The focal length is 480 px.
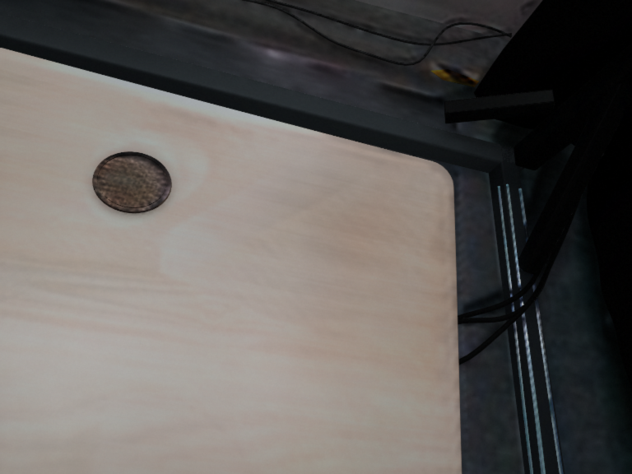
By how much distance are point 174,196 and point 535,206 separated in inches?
47.00

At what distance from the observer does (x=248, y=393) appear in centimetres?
30.0

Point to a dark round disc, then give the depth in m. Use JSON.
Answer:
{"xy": [134, 190], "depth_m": 0.329}

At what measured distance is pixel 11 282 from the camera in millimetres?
287

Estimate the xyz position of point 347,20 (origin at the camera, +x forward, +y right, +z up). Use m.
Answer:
(1.393, 0.092, 0.628)

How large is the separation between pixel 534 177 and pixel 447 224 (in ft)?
3.578

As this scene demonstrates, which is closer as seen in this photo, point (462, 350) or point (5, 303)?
point (5, 303)

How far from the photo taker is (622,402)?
1.132 meters

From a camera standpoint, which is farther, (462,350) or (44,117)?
(462,350)

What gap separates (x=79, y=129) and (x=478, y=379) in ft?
3.163

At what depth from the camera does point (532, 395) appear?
3.308ft

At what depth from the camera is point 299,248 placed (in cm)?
35.0

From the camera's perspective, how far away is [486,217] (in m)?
1.243

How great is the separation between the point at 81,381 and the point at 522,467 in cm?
99.8

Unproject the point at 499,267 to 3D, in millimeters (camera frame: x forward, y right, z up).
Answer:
(1187, 453, -74)

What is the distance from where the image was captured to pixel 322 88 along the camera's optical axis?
1.261 m

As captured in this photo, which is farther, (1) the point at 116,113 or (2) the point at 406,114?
(2) the point at 406,114

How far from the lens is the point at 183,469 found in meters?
0.274
